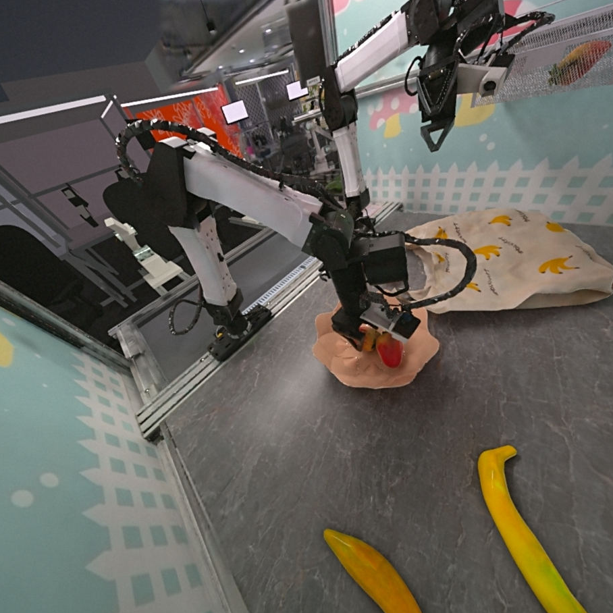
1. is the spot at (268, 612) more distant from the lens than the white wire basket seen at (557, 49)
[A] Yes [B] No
[B] No
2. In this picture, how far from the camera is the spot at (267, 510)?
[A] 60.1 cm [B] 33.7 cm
[B] 33.7 cm
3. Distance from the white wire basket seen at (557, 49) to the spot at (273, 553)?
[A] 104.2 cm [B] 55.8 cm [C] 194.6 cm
[A] 104.2 cm
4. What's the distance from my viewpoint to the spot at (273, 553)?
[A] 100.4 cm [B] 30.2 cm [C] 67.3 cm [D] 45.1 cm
[B] 30.2 cm
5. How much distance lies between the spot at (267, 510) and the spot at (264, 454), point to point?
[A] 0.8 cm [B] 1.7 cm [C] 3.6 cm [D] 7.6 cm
[D] 7.6 cm
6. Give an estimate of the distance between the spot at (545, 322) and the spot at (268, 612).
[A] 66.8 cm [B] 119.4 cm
[A] 66.8 cm
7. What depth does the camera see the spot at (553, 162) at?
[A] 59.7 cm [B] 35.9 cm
[A] 59.7 cm
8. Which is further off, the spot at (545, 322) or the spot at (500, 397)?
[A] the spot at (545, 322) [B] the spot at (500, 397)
[A] the spot at (545, 322)
